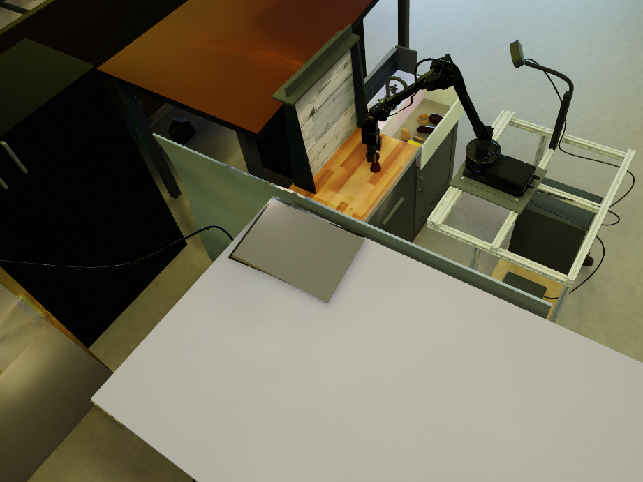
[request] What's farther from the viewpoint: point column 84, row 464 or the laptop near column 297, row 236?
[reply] point column 84, row 464
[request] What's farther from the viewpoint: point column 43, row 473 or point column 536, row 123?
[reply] point column 536, row 123
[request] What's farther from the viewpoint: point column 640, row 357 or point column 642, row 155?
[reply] point column 642, row 155
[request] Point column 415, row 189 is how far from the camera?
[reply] roughly 2.05 metres
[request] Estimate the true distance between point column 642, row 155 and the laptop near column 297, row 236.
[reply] roughly 1.82 metres
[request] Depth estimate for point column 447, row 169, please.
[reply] roughly 2.30 metres
